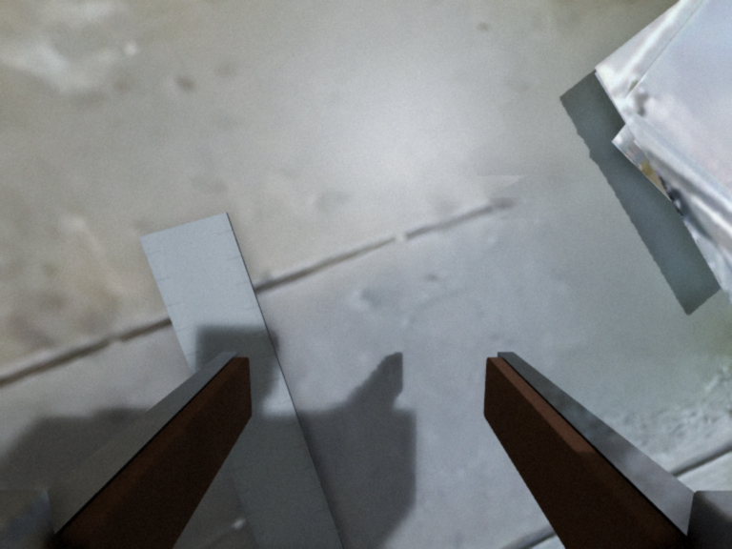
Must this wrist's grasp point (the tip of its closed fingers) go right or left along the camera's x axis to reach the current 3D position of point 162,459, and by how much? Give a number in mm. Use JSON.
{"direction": "left", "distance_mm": 28}

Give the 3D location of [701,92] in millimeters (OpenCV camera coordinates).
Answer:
(126, -68, 125)

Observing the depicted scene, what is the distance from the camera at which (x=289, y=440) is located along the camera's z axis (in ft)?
0.443

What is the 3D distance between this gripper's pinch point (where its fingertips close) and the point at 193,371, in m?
0.083

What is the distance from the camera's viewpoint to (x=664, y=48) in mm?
125

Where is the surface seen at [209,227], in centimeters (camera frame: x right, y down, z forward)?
(-5.8, -1.7, 12.3)

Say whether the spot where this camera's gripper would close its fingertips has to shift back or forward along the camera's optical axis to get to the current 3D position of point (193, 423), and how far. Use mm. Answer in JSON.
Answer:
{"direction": "back", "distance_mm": 26}

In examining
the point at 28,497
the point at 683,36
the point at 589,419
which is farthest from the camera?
the point at 683,36

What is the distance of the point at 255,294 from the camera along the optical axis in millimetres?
129

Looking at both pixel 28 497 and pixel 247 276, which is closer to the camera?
pixel 28 497

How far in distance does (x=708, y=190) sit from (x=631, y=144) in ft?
0.116

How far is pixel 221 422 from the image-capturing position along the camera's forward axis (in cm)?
6.3

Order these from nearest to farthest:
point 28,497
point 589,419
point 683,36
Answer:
point 28,497
point 589,419
point 683,36

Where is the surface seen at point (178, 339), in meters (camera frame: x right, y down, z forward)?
(-0.070, 0.025, 0.126)

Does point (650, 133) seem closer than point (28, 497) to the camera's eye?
No

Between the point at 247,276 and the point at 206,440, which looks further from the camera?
the point at 247,276

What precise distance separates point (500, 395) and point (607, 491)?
3.1 cm

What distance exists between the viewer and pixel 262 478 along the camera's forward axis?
0.444 ft

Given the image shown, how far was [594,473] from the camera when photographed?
4.1 centimetres

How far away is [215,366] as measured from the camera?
7.1 cm

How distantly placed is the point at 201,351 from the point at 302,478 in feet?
0.218

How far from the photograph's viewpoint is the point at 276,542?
0.139 m

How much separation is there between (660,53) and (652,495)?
159 mm

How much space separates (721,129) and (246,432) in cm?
21.8

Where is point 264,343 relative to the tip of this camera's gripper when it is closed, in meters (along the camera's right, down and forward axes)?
(-0.040, 0.000, 0.050)

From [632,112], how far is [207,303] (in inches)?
6.90

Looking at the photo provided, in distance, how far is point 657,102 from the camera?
124 mm
